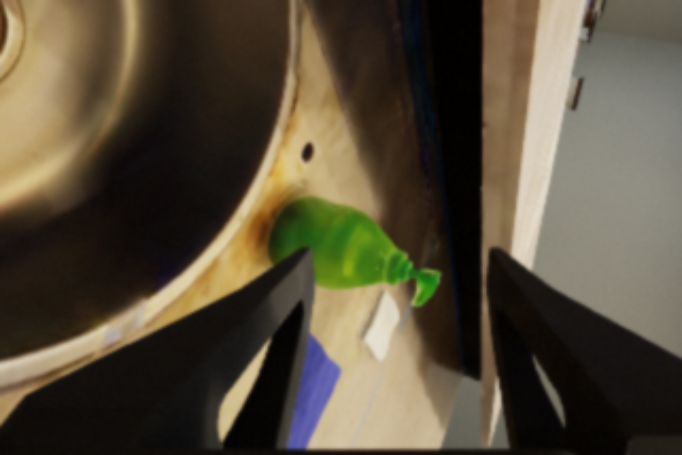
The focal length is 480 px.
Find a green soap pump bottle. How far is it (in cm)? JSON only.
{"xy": [364, 243], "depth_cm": 46.3}
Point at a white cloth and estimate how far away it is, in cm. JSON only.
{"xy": [379, 324], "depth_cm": 85.7}
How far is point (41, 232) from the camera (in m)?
0.393
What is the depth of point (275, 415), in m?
0.107
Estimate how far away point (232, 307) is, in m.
0.089
